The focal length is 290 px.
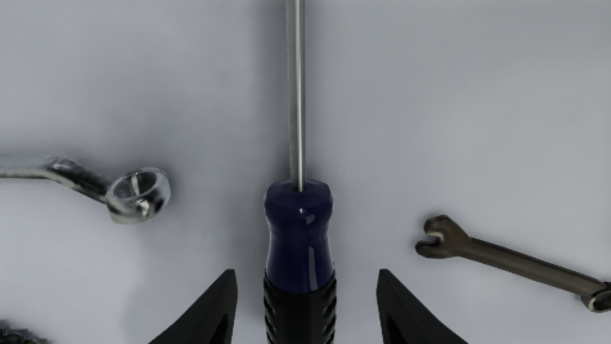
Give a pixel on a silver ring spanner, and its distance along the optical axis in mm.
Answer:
[135,202], 112 mm

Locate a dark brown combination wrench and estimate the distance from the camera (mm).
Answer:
[494,257], 146 mm

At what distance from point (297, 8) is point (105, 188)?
0.10 metres

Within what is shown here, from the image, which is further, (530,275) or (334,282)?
(530,275)

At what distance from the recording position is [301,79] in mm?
95

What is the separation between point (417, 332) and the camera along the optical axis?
0.08 meters

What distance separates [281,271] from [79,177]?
0.09m

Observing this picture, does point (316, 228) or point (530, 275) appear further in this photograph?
point (530, 275)

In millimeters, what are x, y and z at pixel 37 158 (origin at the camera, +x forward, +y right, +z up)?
(115, -106, 5)

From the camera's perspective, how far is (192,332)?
7.3 centimetres

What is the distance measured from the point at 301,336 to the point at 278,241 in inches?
1.81

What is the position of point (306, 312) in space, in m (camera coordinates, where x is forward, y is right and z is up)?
(0.120, 0.000, -0.058)

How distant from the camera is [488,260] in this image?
0.482 ft

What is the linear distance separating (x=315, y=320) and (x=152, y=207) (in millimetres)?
83

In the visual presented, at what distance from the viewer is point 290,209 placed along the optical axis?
0.10 meters

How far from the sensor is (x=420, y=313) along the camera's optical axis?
3.18 inches

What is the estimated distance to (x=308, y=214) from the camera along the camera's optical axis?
0.10 meters

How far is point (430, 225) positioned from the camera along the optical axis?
0.448ft

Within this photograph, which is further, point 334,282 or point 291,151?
point 334,282
